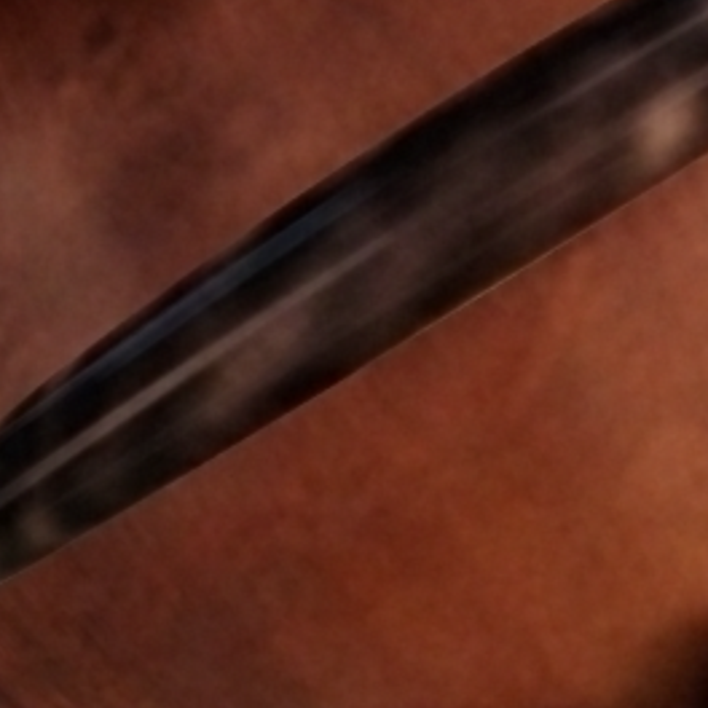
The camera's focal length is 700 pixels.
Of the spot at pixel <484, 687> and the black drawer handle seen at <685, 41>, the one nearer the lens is the black drawer handle seen at <685, 41>.
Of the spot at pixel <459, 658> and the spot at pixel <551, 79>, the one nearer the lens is the spot at pixel <551, 79>.
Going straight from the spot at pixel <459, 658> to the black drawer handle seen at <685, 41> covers 8.2 centimeters.
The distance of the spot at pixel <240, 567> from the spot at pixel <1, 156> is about 5.7 centimeters.
